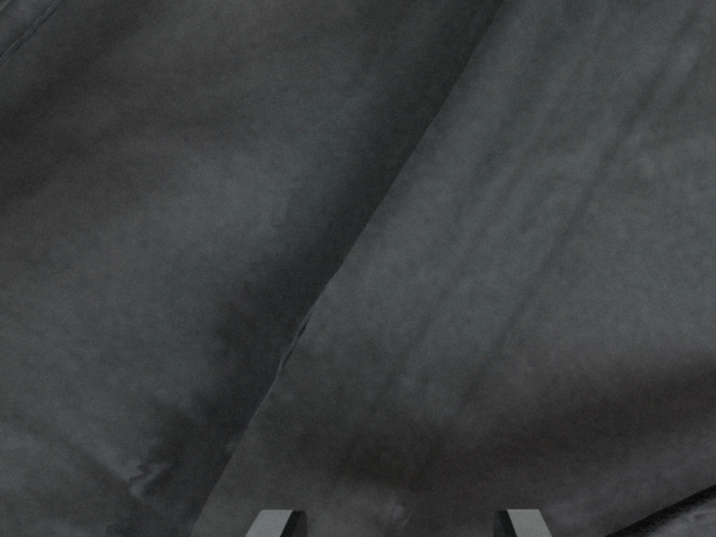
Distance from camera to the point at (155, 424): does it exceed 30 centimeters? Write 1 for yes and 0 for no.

0

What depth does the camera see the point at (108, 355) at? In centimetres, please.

16 centimeters

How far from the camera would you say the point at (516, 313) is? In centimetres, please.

14 centimeters

